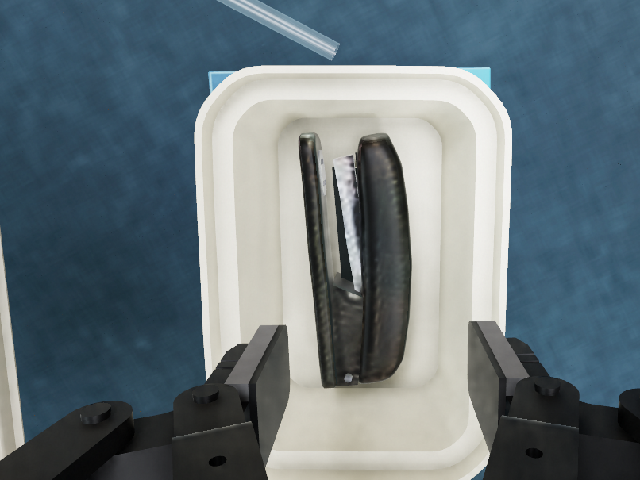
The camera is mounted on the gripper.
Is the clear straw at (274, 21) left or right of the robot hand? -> Left
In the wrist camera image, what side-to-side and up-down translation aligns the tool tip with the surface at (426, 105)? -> Right by 2.1 centimetres; up by 7.0 centimetres
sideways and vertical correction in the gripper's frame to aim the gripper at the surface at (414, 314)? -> Right by 1.8 centimetres; down by 3.5 centimetres
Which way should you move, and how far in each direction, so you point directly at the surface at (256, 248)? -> Left by 5.5 centimetres; up by 0.7 centimetres
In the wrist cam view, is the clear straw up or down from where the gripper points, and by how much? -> Up by 11.7 centimetres
